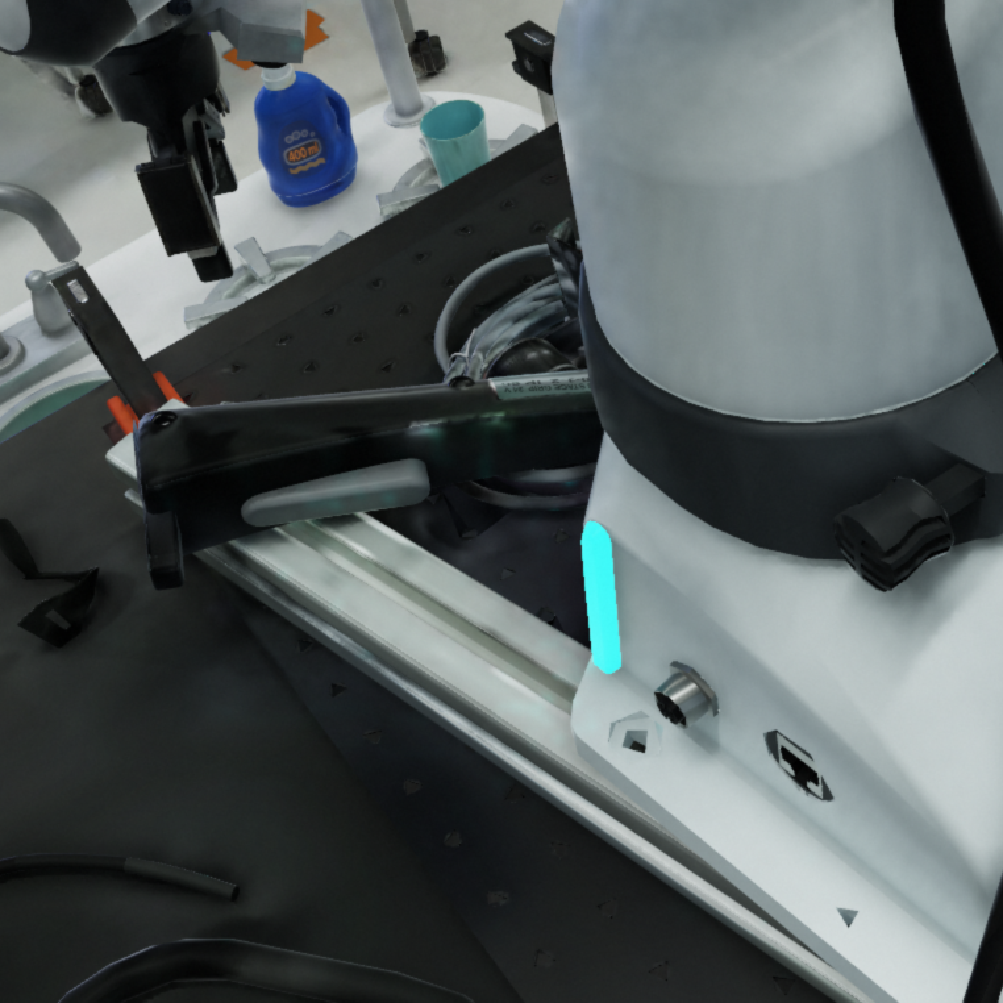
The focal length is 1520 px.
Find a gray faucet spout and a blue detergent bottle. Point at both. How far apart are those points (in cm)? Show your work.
Gray faucet spout: at (65, 240), depth ≈ 105.2 cm
Blue detergent bottle: at (290, 116), depth ≈ 114.1 cm
Difference in the image plane ≈ 17.8 cm
Depth difference = 114.1 - 105.2 = 8.9 cm
Total distance = √(difference in the image plane² + depth difference²) = √(17.8² + 8.9²) = 19.9 cm
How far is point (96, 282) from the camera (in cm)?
119.0
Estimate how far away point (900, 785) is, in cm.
36.0
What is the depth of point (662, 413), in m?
0.362
